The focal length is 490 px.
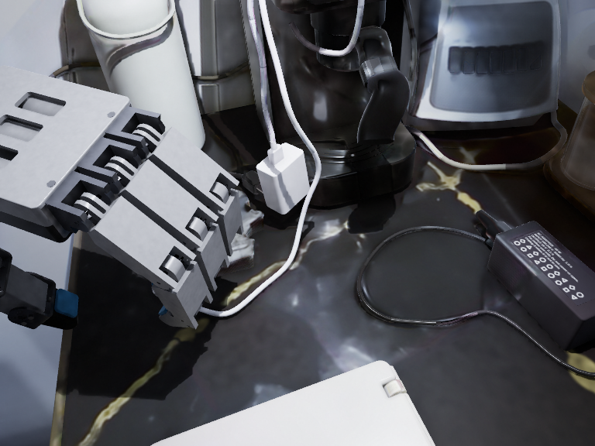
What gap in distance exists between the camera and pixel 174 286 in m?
0.31

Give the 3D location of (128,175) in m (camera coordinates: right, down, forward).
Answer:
(-0.106, -0.030, 0.307)

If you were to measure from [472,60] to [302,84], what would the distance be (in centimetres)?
18.1

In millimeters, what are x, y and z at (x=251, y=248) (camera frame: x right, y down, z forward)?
(-44, 24, 473)

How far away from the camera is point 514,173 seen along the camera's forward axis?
21.93 inches

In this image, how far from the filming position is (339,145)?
0.54 meters

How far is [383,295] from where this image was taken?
447mm

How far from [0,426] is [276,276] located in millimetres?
944

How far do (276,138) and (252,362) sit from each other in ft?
0.86

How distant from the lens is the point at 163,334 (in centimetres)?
43.3

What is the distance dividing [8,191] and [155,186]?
83 millimetres

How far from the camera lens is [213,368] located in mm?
406

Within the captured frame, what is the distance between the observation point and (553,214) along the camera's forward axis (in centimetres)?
50.6

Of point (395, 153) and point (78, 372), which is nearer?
point (78, 372)

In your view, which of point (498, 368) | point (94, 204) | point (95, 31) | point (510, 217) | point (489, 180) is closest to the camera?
point (94, 204)

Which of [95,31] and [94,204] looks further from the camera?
[95,31]

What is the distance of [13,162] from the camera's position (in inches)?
11.89
